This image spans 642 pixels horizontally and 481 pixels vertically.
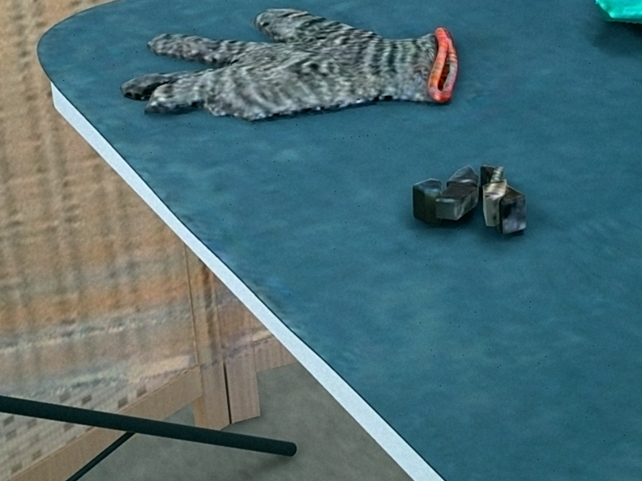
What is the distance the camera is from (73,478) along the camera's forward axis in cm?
219.7

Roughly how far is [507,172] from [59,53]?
11.85 inches

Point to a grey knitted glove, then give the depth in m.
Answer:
[330,54], 1.471 m

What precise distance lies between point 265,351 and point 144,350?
14.1 centimetres

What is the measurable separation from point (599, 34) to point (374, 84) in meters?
0.143

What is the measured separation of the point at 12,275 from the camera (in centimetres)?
216.9

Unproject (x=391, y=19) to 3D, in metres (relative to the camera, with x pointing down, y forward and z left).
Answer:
(-0.131, 1.523, -0.041)

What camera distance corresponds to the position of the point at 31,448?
7.418ft

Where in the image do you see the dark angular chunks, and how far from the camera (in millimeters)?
[428, 192], 1320 millimeters

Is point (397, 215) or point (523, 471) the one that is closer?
point (523, 471)

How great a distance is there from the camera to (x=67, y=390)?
2.269 m

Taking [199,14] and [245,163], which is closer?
[245,163]

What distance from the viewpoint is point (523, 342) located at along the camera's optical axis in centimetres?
123.9

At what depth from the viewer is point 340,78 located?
144.8 centimetres

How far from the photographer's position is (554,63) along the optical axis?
1.465 metres

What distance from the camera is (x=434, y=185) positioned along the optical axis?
1325mm

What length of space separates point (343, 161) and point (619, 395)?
0.257m

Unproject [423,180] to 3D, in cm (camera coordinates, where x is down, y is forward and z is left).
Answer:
(-3.2, 136.9, -5.5)

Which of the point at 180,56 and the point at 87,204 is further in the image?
the point at 87,204
